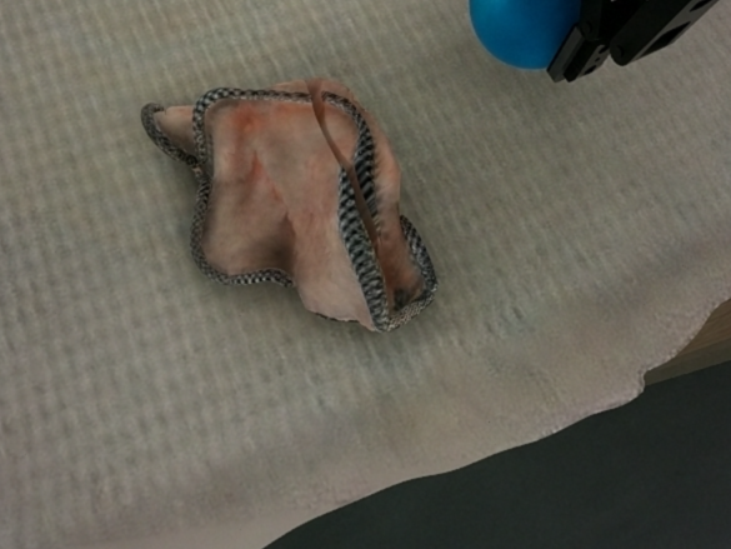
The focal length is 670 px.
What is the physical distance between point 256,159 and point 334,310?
76 mm

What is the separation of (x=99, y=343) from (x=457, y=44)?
246mm

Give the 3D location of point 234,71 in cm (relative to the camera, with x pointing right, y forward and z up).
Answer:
(-7.0, 35.8, 10.8)

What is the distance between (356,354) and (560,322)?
0.102 m

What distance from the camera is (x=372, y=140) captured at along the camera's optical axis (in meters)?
0.284

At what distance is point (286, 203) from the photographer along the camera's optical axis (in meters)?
0.298

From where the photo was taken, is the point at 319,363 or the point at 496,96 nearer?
the point at 319,363

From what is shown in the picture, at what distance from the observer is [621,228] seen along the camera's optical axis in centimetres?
34.8

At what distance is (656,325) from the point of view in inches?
13.13

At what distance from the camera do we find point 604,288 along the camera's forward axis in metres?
0.337

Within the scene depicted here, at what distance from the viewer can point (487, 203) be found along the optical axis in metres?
0.346

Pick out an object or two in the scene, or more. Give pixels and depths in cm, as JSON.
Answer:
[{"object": "pink cloth", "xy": [269, 214], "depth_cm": 30.0}]

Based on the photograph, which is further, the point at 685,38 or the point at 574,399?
the point at 685,38

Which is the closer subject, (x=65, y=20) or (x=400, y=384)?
(x=400, y=384)

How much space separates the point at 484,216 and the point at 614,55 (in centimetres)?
10.4

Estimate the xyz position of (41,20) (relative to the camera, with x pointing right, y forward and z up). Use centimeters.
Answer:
(-17.3, 35.8, 13.6)

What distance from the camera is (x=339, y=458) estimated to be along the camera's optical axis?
0.302 meters

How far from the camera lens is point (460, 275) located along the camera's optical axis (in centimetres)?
33.3
